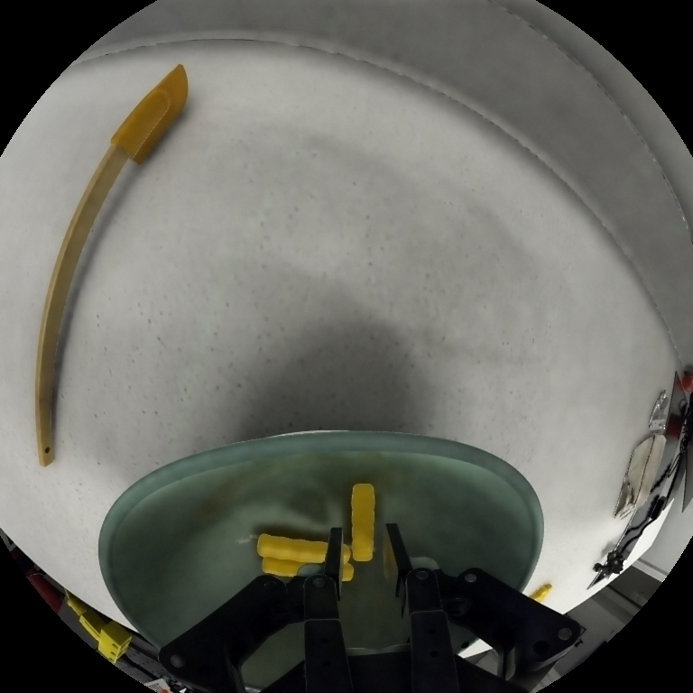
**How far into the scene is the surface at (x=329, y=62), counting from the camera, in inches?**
5.2

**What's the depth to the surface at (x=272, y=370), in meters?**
0.134

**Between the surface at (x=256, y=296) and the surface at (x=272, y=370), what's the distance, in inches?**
1.5

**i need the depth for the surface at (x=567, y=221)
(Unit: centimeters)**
17.0

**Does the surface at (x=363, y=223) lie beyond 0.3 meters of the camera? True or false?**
False

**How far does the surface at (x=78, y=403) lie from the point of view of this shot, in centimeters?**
11.1

